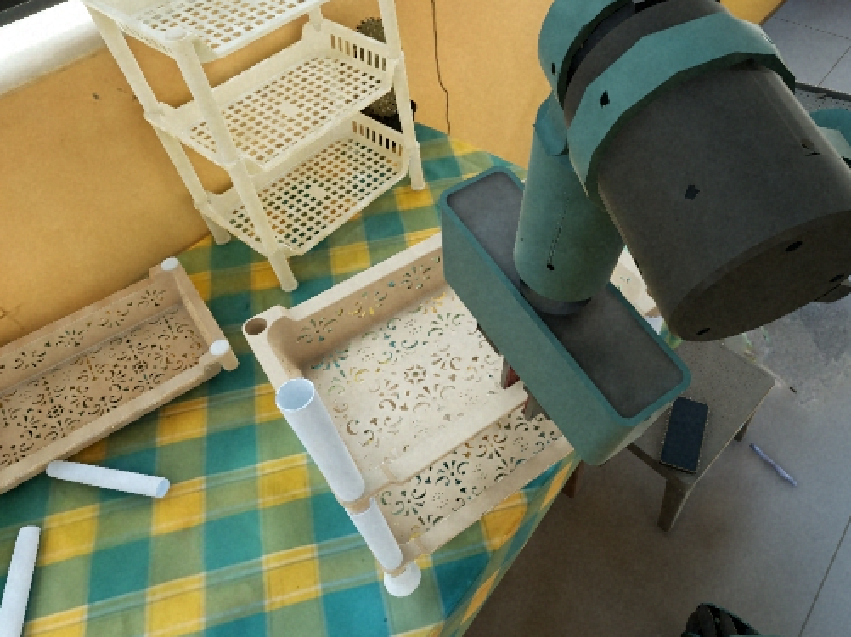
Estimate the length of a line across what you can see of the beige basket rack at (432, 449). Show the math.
Real size: about 22.0 cm
Opposite edges: (346, 280), (479, 517)
Apparent size = sqrt((479 - 346)^2 + (517 - 280)^2) = 272 px
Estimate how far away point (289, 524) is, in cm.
57.8
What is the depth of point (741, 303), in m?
0.147
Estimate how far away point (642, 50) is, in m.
0.146
